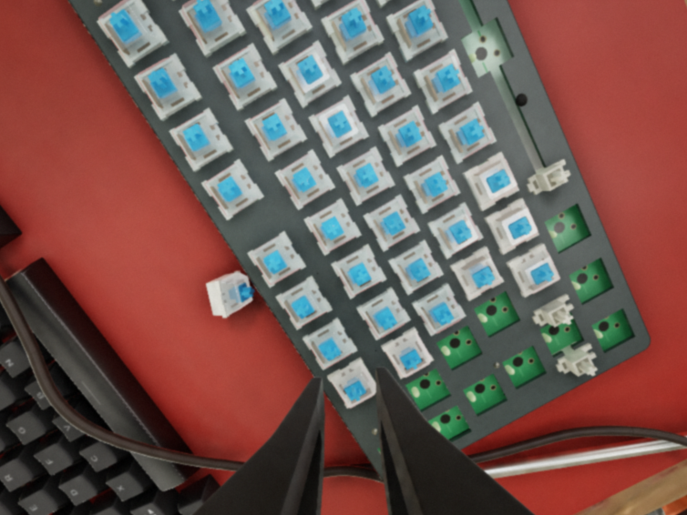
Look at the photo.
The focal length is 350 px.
1. Estimate the distance from the camera to the long screwdriver seen at x=534, y=465. In cm, please. Roughly is fine. Format: JSON
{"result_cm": 16}
2. depth from camera for the usb cable seen at x=157, y=452
In cm, please. Roughly is fine. Format: JSON
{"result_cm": 15}
3. camera to the space keycap seen at x=145, y=424 distance pls
In cm, please. Roughly is fine. Format: JSON
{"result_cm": 15}
4. Tell me the distance from the camera to the surface at x=21, y=500. In cm, please. Roughly is fine. Format: JSON
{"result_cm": 16}
5. So how far away from us is the surface at x=20, y=275 in this picture? In cm, please. Roughly is fine. Format: JSON
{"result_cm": 14}
